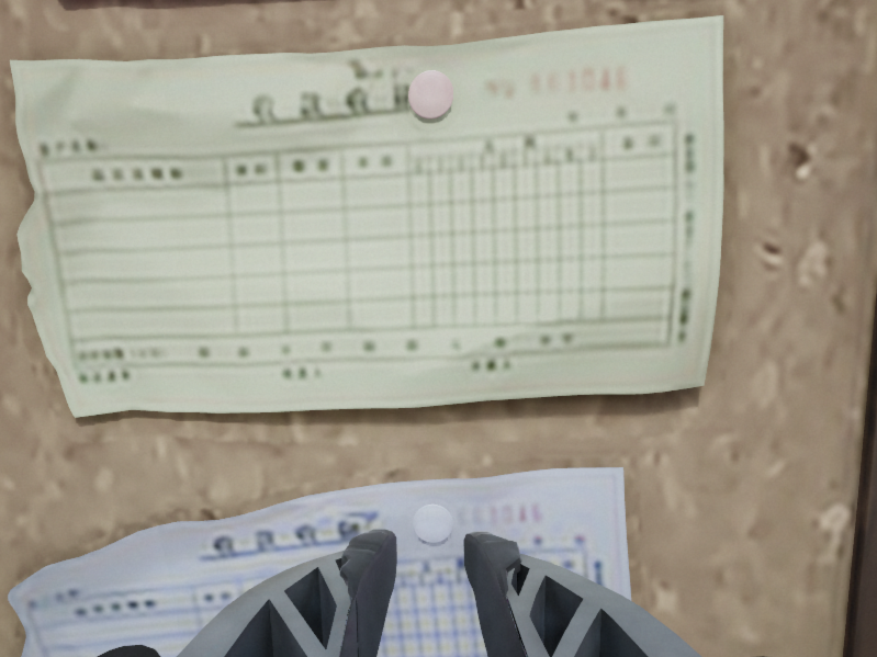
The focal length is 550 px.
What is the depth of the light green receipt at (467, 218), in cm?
13.2
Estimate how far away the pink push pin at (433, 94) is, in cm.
12.2
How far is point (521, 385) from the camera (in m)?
0.137
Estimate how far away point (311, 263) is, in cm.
13.7
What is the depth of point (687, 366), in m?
0.134
